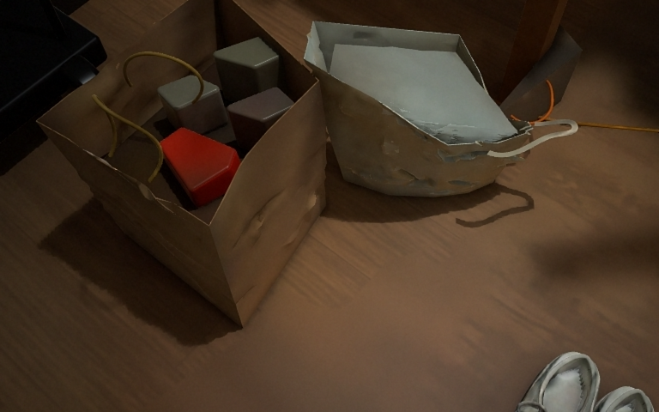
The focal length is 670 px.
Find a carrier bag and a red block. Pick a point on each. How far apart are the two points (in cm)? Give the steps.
Carrier bag: pixel (397, 99), depth ≈ 93.1 cm
Red block: pixel (192, 159), depth ≈ 90.4 cm
Offset in the image plane ≈ 29.3 cm
Depth offset = 93.1 - 90.4 = 2.7 cm
Distance = √(offset in the image plane² + depth offset²) = √(29.3² + 2.7²) = 29.4 cm
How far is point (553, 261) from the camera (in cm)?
109.1
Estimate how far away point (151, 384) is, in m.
1.01
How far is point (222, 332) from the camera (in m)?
1.05
